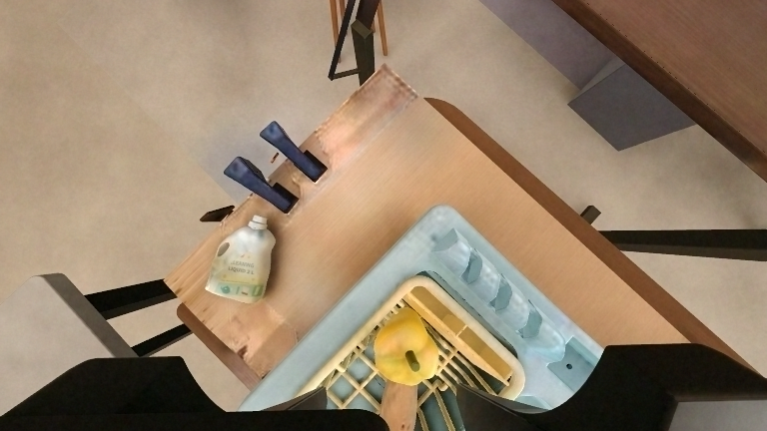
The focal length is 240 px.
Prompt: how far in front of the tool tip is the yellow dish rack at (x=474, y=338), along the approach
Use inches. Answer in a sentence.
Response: The approach-axis offset between the TCP and the yellow dish rack at (x=474, y=338) is 3.7 in.

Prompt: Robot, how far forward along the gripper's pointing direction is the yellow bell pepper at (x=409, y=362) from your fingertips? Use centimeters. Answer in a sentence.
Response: The axial distance from the jaws to the yellow bell pepper at (x=409, y=362) is 3.2 cm.

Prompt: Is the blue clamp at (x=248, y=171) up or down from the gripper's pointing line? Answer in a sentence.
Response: In the tool frame, the vertical direction toward the blue clamp at (x=248, y=171) is up.

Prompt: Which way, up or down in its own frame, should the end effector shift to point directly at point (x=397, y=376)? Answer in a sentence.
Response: In the end effector's frame, the vertical direction toward point (x=397, y=376) is down.

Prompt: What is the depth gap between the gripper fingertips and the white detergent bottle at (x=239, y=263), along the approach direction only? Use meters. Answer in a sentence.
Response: Along the tool axis, the white detergent bottle at (x=239, y=263) sits beyond the tool tip by 0.136 m.

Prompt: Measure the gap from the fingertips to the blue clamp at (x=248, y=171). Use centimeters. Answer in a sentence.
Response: The blue clamp at (x=248, y=171) lies roughly 23.8 cm from the fingertips.

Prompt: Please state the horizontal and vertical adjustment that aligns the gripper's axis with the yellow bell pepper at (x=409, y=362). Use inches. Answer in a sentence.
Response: Aligning the claw with the yellow bell pepper at (x=409, y=362) in the gripper's frame takes 0.6 in right and 0.5 in down.

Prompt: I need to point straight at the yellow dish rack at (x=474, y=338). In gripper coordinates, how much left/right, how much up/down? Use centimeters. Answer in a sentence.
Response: The alignment correction needed for the yellow dish rack at (x=474, y=338) in the tool frame is 8.6 cm right and 4.9 cm down.

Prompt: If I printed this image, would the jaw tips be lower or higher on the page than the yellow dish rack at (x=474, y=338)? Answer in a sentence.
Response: In the image, the jaw tips appear lower than the yellow dish rack at (x=474, y=338).

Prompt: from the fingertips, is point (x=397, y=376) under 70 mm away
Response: yes

